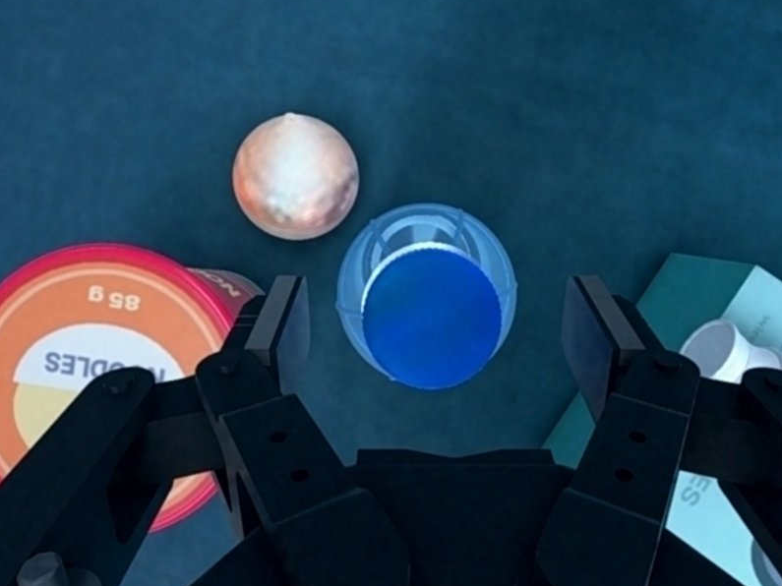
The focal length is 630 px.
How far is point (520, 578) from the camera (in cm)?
7.7
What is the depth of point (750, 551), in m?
0.273
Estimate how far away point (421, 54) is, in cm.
35.3
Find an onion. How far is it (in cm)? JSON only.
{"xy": [277, 160], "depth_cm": 29.3}
